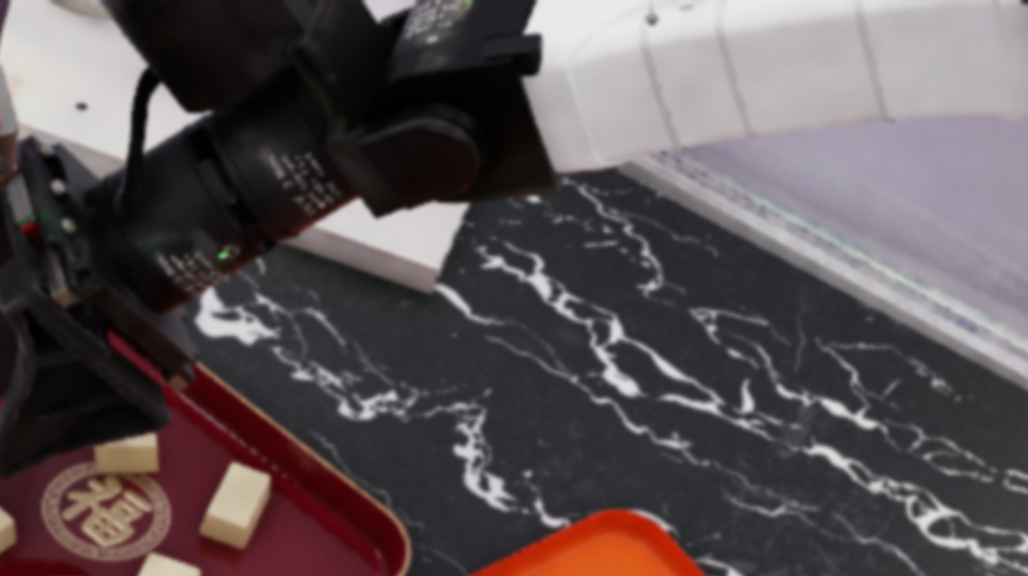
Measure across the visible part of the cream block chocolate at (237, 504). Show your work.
True span ≈ 3.6 cm
Edge pixels: (221, 541), (253, 470)
Span in the image = √((253 - 221)² + (541 - 470)²) = 78 px
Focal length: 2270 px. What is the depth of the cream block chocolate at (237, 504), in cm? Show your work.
Depth = focal length × true span / span in the image = 2270 × 3.6 / 78 = 104.8 cm
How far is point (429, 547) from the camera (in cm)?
102.3
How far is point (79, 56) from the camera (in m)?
1.163
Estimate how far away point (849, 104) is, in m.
0.759
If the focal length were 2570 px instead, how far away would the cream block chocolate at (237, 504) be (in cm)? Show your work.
Depth = focal length × true span / span in the image = 2570 × 3.6 / 78 = 118.6 cm
